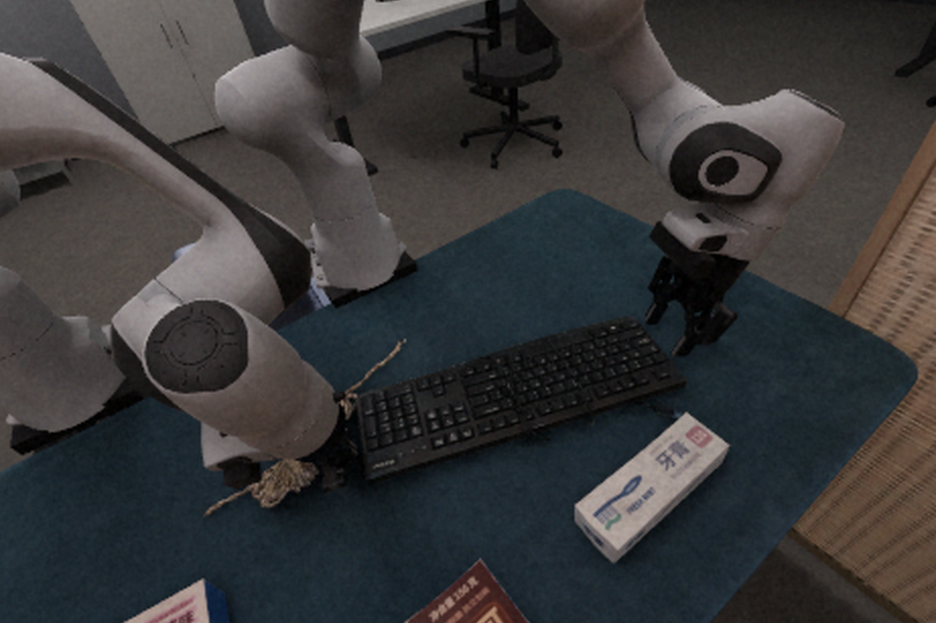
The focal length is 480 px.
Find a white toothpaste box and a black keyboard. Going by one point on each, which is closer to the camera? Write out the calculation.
White toothpaste box: pixel (620, 518), depth: about 50.9 cm
Black keyboard: pixel (470, 404), depth: about 66.8 cm
Compare the depths: 50.9 < 66.8
Closer: white toothpaste box
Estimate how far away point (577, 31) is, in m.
0.440
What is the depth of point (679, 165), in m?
0.514
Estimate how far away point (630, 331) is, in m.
0.721
